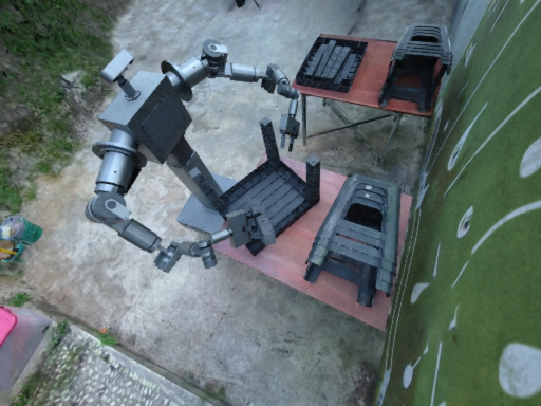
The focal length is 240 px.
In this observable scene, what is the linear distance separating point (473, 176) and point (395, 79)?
115.5 centimetres

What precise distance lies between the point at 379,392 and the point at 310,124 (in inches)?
98.34

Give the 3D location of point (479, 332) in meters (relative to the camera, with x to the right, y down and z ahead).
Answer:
(0.665, 0.412, 0.781)

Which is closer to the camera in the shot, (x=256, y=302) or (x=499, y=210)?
(x=499, y=210)

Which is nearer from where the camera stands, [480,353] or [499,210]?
[480,353]

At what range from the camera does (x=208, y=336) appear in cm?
201.7

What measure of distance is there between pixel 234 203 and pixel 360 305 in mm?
976

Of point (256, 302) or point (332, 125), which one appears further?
point (332, 125)

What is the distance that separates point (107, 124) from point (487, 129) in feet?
5.779

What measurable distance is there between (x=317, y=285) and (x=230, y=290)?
40.91 inches

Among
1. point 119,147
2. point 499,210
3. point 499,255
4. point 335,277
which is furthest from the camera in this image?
point 335,277

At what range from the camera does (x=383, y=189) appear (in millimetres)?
1267

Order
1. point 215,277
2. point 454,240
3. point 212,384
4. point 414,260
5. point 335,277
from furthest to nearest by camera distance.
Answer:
point 215,277, point 212,384, point 414,260, point 335,277, point 454,240

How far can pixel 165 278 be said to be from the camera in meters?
2.275

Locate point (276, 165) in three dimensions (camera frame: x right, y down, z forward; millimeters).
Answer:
(40, -258, 1686)

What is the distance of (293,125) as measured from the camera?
1.388 m

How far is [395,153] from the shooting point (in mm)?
2510

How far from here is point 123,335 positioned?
6.939 feet

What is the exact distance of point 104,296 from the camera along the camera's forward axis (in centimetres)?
228.5

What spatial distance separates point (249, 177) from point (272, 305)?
3.613 feet

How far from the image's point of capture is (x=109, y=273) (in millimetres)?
2376

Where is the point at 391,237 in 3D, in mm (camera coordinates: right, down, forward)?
(544, 154, 1101)

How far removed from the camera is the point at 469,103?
1531 millimetres
